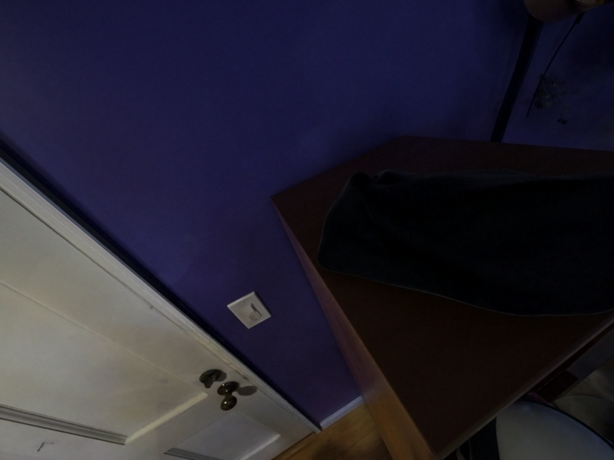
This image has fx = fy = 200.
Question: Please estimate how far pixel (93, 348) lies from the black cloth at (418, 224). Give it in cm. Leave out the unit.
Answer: 72.5

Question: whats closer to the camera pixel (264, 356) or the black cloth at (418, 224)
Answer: black cloth at (418, 224)

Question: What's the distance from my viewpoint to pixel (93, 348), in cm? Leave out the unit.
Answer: 46.8

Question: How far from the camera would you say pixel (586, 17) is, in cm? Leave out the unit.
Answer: 54.1

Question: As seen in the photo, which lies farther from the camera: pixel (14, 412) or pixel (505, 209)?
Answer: pixel (14, 412)

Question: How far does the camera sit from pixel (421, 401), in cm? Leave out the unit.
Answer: 11.3

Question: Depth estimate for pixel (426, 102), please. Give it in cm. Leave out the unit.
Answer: 47.9

